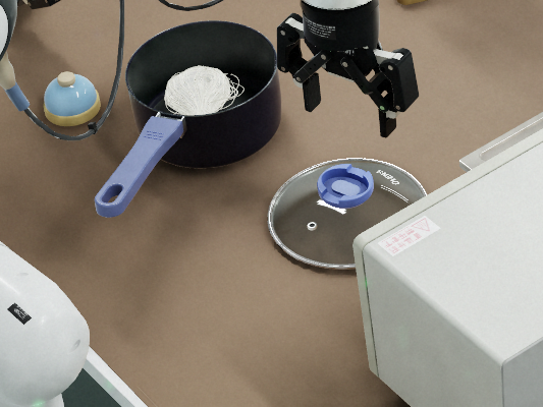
Question: the depth at the white vermicelli near (200,88)? Report lengths in m. Use a full sentence.
Answer: Judging by eye, the white vermicelli near (200,88) is 2.25m from the camera.

Question: Estimate depth: the surface at (514,169). Report lengths in m. Use a full sentence.
Answer: From the lens, the surface at (514,169) is about 1.86m away.

Question: How far into the scene is the surface at (230,265), counting from the camera? Report lengths in m. Use a full sentence.
Answer: The z-distance from the camera to the surface at (230,265) is 2.09m.

